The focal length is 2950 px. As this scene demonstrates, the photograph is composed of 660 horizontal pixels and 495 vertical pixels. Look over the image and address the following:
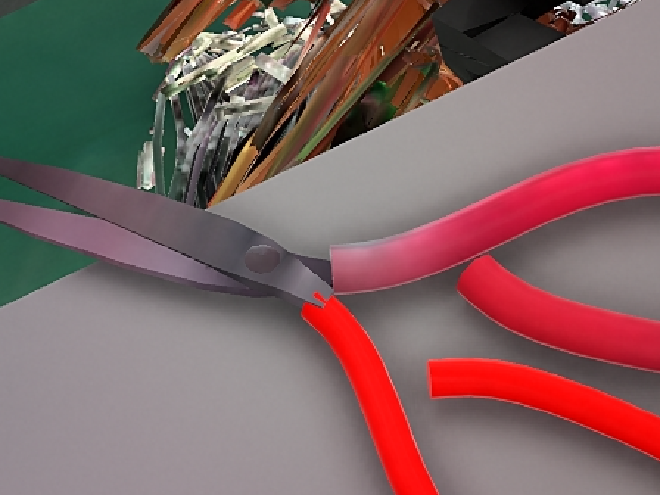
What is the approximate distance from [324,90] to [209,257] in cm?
51.0

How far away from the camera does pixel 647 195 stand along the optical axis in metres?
0.48

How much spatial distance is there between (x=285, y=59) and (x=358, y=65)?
6.8 centimetres

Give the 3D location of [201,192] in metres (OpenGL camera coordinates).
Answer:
(-0.044, 0.019, -1.016)

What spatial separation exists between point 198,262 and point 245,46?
23.86 inches

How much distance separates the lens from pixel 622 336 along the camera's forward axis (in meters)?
0.45

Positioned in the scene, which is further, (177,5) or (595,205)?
(177,5)

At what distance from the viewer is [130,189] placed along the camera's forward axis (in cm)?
47.4

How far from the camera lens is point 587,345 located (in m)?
0.46

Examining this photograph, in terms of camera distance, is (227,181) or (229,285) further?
(227,181)

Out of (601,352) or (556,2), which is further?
(556,2)

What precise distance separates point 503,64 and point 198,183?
0.18m

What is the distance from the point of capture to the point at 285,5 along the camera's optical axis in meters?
0.98

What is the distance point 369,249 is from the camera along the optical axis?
1.521 ft

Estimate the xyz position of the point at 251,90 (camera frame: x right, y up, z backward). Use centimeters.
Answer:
(-2.8, 5.6, -105.1)

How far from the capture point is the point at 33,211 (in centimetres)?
47.4

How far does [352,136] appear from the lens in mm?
940

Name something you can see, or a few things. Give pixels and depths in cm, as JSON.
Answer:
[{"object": "red scissors", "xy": [201, 260], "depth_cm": 46.7}]
